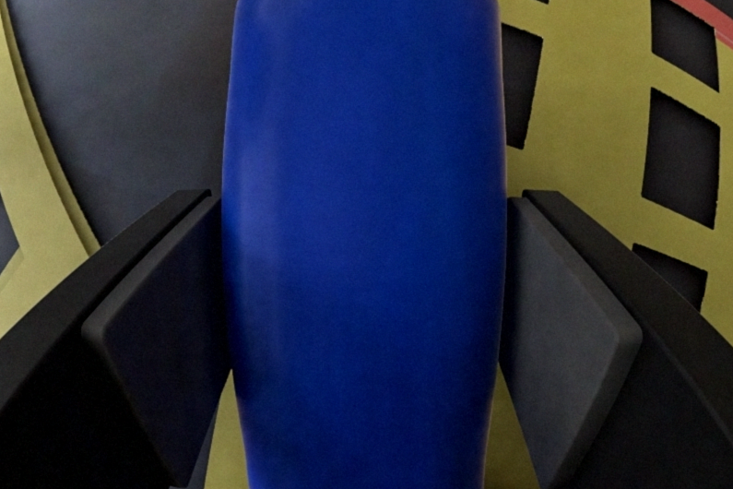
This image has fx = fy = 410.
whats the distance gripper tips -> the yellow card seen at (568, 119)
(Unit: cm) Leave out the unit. 8.0
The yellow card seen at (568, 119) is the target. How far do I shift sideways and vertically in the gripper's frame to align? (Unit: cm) 5.8 right / 1.9 up
